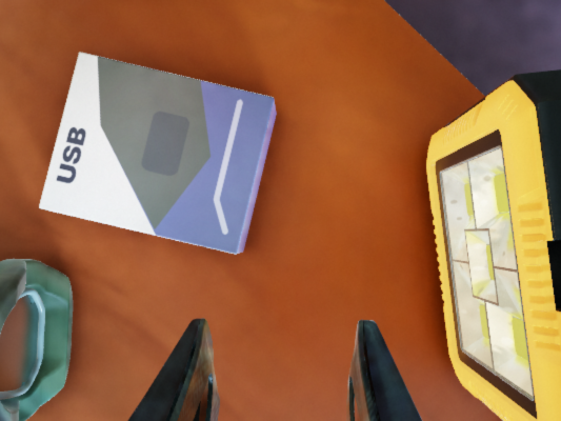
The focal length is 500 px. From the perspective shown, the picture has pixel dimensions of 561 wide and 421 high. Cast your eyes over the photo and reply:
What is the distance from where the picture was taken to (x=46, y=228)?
0.32 meters

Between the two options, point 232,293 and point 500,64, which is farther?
point 500,64

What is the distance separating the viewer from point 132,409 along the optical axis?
12.36 inches

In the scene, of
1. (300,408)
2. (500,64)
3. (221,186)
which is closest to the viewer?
(221,186)

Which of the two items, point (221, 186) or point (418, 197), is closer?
point (221, 186)

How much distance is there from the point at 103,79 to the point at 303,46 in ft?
0.41

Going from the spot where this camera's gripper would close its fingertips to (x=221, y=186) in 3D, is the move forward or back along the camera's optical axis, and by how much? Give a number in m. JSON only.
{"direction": "forward", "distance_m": 0.164}

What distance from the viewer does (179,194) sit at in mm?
282

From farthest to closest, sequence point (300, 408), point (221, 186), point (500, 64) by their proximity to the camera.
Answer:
1. point (500, 64)
2. point (300, 408)
3. point (221, 186)

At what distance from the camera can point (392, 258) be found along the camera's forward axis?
0.31 metres

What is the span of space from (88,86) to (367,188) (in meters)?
0.18

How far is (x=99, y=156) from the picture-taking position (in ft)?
0.93

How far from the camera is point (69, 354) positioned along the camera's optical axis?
31.2 cm

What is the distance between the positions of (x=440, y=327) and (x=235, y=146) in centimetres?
17.1

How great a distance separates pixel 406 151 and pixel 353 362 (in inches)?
9.00

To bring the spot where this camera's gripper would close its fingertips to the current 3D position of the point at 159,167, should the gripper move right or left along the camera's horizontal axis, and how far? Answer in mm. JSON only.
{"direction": "left", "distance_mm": 68}

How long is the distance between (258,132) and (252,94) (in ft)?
0.07

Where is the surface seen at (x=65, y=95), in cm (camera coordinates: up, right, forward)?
(7.4, -13.7, 32.4)

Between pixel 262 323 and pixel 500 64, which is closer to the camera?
pixel 262 323

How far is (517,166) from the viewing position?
0.18 meters

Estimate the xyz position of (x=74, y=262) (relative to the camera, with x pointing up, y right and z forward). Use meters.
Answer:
(-0.033, -0.130, 0.319)

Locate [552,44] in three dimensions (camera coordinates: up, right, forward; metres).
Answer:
(0.451, 0.738, 1.317)

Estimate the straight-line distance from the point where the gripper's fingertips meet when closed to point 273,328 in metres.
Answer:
0.20

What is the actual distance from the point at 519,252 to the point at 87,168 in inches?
8.90

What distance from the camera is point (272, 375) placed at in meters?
0.31

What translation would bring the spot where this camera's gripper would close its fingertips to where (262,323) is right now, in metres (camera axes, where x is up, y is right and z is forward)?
(-0.041, -0.011, 0.196)

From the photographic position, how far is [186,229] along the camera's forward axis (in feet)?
0.92
